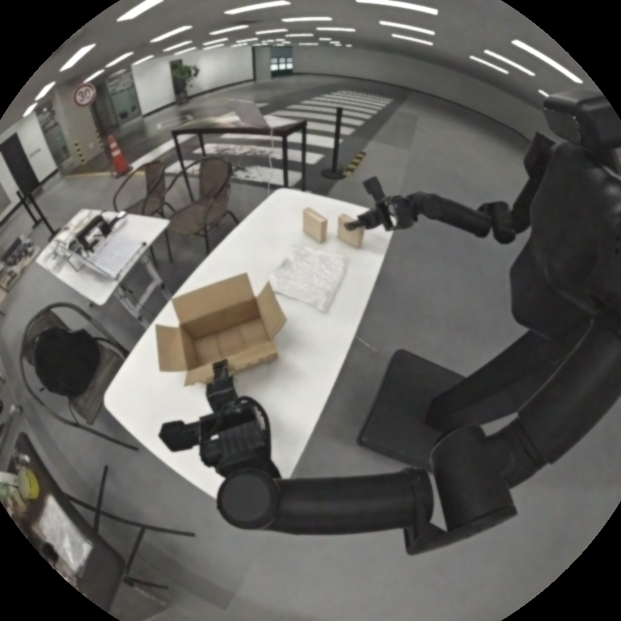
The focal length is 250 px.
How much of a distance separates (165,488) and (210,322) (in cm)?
119.6

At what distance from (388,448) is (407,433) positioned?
11.8 cm

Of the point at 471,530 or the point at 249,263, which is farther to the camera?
the point at 249,263

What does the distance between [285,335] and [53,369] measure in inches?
45.38

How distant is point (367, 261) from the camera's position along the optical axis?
86.5 centimetres

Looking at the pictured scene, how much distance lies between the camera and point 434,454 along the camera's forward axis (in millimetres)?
231

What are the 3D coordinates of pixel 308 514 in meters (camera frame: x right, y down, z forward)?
(-0.002, 0.215, 0.203)

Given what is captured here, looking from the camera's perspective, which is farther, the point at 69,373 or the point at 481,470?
the point at 69,373

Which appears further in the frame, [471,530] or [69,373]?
[69,373]

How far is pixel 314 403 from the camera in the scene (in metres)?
0.593

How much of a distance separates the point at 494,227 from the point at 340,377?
1140 millimetres

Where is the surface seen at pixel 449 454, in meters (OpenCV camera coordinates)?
(0.150, 0.154, 0.210)

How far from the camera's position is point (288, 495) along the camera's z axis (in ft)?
0.729

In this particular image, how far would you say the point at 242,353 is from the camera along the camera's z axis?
0.544m

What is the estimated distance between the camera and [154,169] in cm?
166.4

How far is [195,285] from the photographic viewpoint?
2.613 ft

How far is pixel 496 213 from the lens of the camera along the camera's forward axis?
1.904ft
